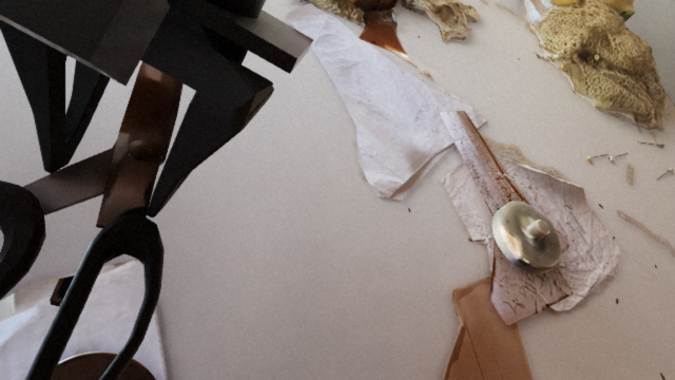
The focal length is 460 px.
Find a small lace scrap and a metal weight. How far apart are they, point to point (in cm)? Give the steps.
Small lace scrap: at (451, 29), depth: about 58.5 cm
Metal weight: at (535, 233), depth: about 40.6 cm
Offset in the image plane: about 24.5 cm
Depth offset = 58.5 - 40.6 = 17.9 cm
Distance = sqrt(offset in the image plane^2 + depth offset^2) = sqrt(24.5^2 + 17.9^2) = 30.3 cm
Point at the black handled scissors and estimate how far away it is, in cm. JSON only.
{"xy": [140, 157], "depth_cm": 22.0}
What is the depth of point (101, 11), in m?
0.086
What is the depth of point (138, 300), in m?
0.267
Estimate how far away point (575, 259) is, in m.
0.444
